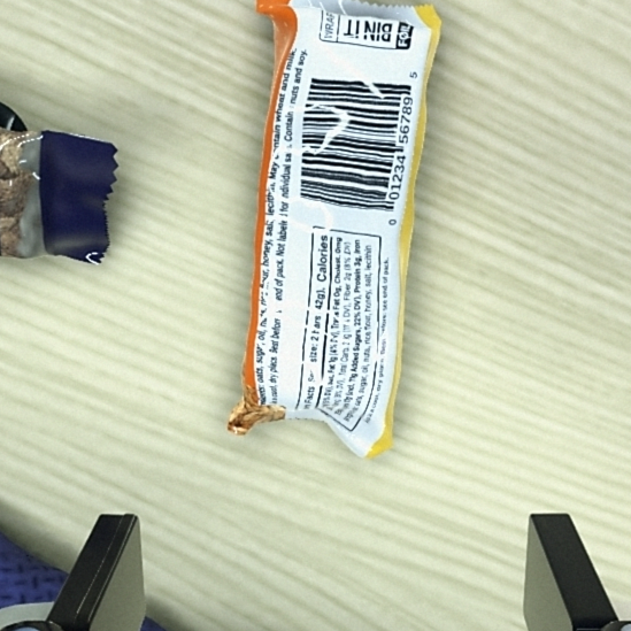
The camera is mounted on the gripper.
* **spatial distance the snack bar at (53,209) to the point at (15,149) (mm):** 19
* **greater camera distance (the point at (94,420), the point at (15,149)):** point at (94,420)
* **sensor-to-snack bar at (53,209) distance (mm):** 252
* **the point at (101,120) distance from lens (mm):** 263
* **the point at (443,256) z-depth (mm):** 273
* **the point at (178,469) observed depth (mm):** 293
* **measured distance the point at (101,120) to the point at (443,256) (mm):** 101
